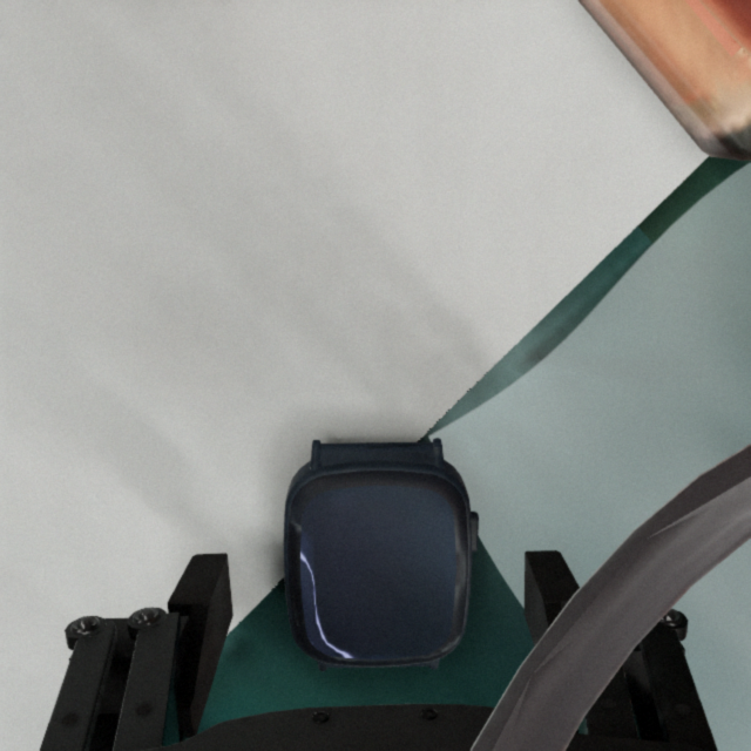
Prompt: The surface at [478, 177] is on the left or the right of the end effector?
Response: Right

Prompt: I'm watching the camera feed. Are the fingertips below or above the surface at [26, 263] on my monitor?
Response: Below

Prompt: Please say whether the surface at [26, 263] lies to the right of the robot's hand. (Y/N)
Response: N

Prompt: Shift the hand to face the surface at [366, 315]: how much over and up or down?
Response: Left: 0.2 cm and up: 5.4 cm

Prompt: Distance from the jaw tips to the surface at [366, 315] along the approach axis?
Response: Approx. 2.1 cm

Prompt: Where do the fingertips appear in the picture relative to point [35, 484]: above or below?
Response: Below

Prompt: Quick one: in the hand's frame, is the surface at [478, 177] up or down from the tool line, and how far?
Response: Up: 8.3 cm

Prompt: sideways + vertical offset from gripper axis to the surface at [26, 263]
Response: Left: 7.5 cm and up: 6.5 cm

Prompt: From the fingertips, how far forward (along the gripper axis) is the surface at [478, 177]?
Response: Approx. 2.1 cm

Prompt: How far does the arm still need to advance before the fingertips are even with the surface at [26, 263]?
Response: Approx. 2.1 cm

